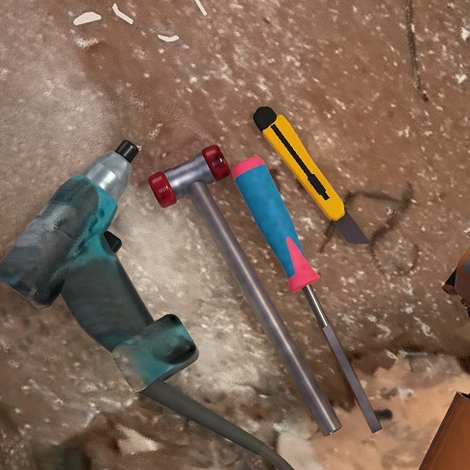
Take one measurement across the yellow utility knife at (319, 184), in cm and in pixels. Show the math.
Physical span ≈ 15.8 cm
Opposite edges: (259, 107), (365, 243)
Span in the image = sqrt((365 - 259)^2 + (243 - 107)^2) = 172 px
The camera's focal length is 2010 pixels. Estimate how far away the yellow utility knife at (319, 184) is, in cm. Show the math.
Depth = focal length * physical span / span in the image = 2010 * 15.8 / 172 = 184.6 cm
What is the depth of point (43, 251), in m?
1.763
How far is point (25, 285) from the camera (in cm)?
175.7
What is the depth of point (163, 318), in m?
1.755
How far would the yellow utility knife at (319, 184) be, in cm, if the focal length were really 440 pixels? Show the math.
Depth = focal length * physical span / span in the image = 440 * 15.8 / 172 = 40.4 cm
